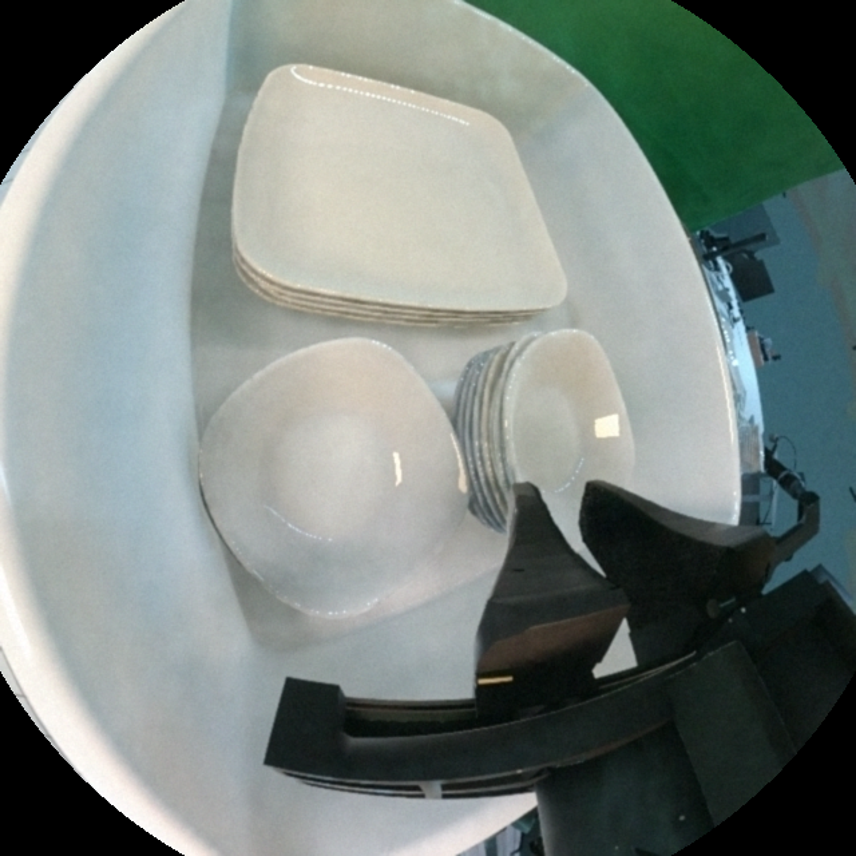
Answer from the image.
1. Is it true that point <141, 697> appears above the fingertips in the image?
no
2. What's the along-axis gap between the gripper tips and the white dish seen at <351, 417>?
approx. 7.5 cm
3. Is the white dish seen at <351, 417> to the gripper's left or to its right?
left
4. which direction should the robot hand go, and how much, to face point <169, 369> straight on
15.5 cm to the left, 4.7 cm up
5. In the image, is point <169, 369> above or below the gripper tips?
above
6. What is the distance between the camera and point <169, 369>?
approx. 11.1 cm
